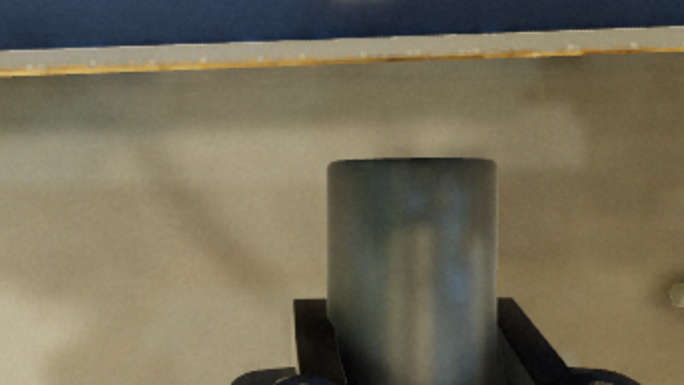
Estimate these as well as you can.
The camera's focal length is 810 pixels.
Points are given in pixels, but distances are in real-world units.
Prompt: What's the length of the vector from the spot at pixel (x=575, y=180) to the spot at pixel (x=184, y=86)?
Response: about 4.5 in

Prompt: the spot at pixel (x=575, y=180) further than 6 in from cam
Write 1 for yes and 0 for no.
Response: 1

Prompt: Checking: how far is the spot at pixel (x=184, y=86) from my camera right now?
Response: about 8.9 in

